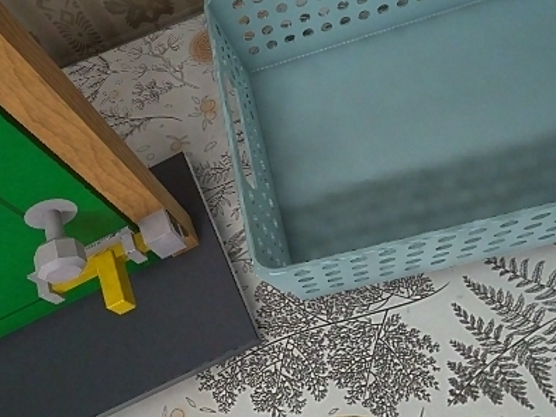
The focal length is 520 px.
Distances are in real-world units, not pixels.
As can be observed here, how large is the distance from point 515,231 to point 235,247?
6.74 inches

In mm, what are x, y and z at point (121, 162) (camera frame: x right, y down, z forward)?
(-76, -22, 243)

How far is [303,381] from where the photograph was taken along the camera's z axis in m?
0.32

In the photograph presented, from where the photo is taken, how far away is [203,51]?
44.0 cm

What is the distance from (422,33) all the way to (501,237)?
0.19 meters

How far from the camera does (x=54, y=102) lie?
0.19 m

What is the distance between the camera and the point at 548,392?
0.974ft

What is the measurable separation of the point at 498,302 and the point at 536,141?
10.8 cm

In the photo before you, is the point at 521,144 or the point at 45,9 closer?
the point at 521,144

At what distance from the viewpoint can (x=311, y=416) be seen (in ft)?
1.02

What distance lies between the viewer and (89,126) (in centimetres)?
21.5

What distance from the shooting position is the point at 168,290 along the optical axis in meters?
0.34

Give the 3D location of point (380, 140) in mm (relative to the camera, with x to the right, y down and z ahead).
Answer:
(71, -49, 369)

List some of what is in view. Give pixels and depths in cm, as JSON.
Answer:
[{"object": "light blue plastic basket", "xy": [380, 144], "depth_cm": 36.7}]

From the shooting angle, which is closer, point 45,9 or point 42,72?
point 42,72

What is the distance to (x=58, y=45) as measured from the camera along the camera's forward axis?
47.4cm

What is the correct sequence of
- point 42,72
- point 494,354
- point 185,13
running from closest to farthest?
point 42,72, point 494,354, point 185,13

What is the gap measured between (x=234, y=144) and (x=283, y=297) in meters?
0.11
